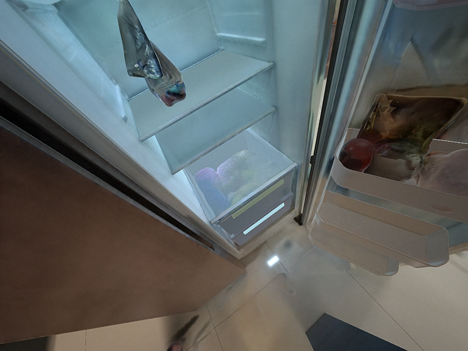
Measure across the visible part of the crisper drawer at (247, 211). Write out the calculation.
Physical span ≈ 40.2 cm
Edges: (223, 228), (291, 181)
Span in the image = sqrt((291 - 223)^2 + (228 - 181)^2) = 83 px
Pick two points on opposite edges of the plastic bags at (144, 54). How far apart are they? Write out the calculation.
Physical span ≈ 9.1 cm
Edges: (126, 68), (156, 46)
Span in the image = sqrt((156 - 126)^2 + (68 - 46)^2) = 37 px
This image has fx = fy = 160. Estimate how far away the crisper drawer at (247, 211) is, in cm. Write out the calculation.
Depth = focal length * physical span / span in the image = 160 * 40.2 / 83 = 77.5 cm
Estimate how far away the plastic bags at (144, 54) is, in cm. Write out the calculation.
Depth = focal length * physical span / span in the image = 160 * 9.1 / 37 = 39.4 cm
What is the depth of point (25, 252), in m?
0.22
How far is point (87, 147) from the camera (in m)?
0.24
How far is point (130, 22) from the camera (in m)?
0.37
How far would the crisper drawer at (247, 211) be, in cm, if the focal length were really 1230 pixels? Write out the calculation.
Depth = focal length * physical span / span in the image = 1230 * 40.2 / 83 = 595.7 cm
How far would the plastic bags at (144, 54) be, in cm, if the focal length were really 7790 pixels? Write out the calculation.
Depth = focal length * physical span / span in the image = 7790 * 9.1 / 37 = 1915.9 cm
